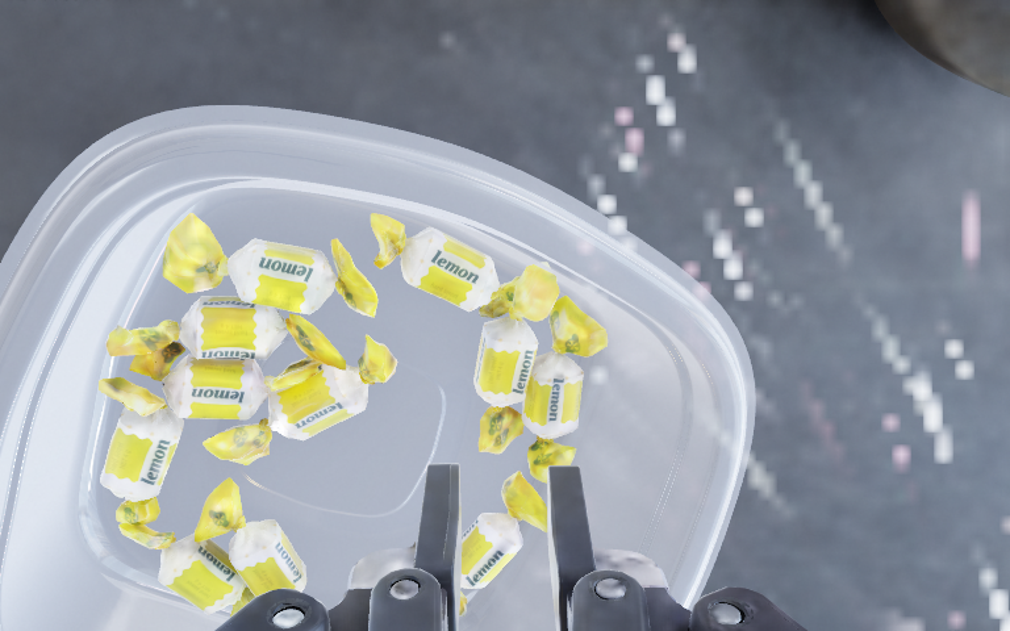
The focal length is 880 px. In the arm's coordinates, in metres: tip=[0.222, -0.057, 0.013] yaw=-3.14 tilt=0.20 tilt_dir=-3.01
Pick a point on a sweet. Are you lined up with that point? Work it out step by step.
Sweet: at (513, 372)
Where the gripper would land: (460, 376)
Gap right in the image ≈ 0.013 m
Gap up in the image ≈ 0.006 m
Image right, in the arm's axes = (cos(yaw), sin(yaw)) = (cos(-3.14), sin(-3.14)) = (-1.000, -0.002)
Image up, in the arm's axes = (-sin(yaw), cos(yaw)) = (0.002, -1.000)
Move = gap right · image right + gap up · image up = 0.013 · (-1.000, -0.002) + 0.006 · (0.002, -1.000) = (-0.013, -0.006) m
Target = tip + move = (0.222, -0.057) + (-0.013, -0.006) = (0.209, -0.063) m
Distance to move = √((-0.013)² + (-0.006)²) = 0.014 m
Lined up (within 0.02 m)? 0.014 < 0.02, so yes
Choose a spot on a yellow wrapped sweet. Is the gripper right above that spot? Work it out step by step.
Yellow wrapped sweet: at (433, 260)
Where the gripper would land: (460, 376)
Gap right in the image ≈ -0.009 m
Gap up in the image ≈ 0.039 m
Image right, in the arm's axes = (cos(yaw), sin(yaw)) = (cos(-3.14), sin(-3.14)) = (-1.000, -0.002)
Image up, in the arm's axes = (-sin(yaw), cos(yaw)) = (0.002, -1.000)
Move = gap right · image right + gap up · image up = -0.009 · (-1.000, -0.002) + 0.039 · (0.002, -1.000) = (0.009, -0.039) m
Target = tip + move = (0.222, -0.057) + (0.009, -0.039) = (0.231, -0.096) m
Distance to move = √(0.009² + (-0.039)²) = 0.040 m
Lined up (within 0.02 m)? 0.040 ≥ 0.02, so no
